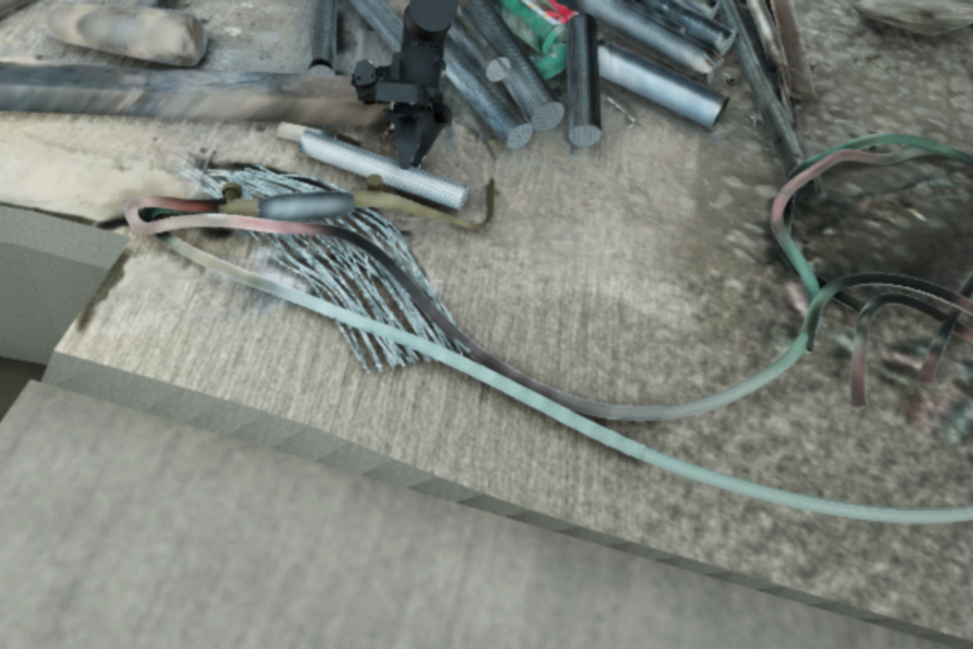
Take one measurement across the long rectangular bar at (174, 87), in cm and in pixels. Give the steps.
Real span ≈ 6.9 cm
Edge pixels: (173, 118), (176, 69)
Span in the image = sqrt((176 - 173)^2 + (118 - 69)^2) = 49 px
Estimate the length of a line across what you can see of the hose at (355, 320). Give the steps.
Real span ≈ 61.3 cm
Edge pixels: (157, 232), (644, 449)
Span in the image = sqrt((644 - 157)^2 + (449 - 232)^2) = 533 px
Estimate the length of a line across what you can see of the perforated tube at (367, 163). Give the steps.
Real span ≈ 23.9 cm
Edge pixels: (298, 139), (465, 198)
Span in the image = sqrt((465 - 298)^2 + (198 - 139)^2) = 177 px
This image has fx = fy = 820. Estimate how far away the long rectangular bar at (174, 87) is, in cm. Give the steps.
Distance from the camera = focal length * real span / span in the image = 820 * 6.9 / 49 = 115.5 cm
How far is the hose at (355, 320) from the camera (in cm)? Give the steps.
Distance from the camera = focal length * real span / span in the image = 820 * 61.3 / 533 = 94.3 cm
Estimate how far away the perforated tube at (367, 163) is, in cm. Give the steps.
Distance from the camera = focal length * real span / span in the image = 820 * 23.9 / 177 = 110.7 cm
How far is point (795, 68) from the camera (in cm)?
129.7
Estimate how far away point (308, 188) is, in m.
1.054
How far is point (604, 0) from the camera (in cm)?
132.3
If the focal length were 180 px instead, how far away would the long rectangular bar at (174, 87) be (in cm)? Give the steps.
Distance from the camera = focal length * real span / span in the image = 180 * 6.9 / 49 = 25.3 cm
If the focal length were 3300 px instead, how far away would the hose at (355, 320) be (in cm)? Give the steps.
Distance from the camera = focal length * real span / span in the image = 3300 * 61.3 / 533 = 379.5 cm
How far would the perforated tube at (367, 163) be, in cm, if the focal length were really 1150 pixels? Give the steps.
Distance from the camera = focal length * real span / span in the image = 1150 * 23.9 / 177 = 155.3 cm
